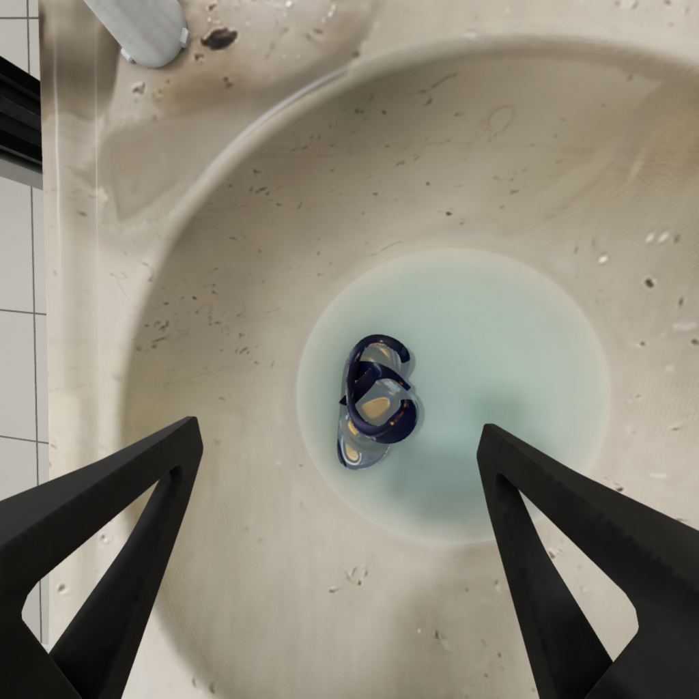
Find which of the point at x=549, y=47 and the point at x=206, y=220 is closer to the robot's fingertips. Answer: the point at x=206, y=220
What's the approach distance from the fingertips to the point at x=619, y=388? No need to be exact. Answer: about 7 inches
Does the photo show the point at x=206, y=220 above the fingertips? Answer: yes
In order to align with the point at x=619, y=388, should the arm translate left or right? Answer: right
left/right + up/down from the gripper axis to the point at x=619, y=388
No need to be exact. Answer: 10 inches to the right and 4 inches down
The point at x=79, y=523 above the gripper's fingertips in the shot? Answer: no
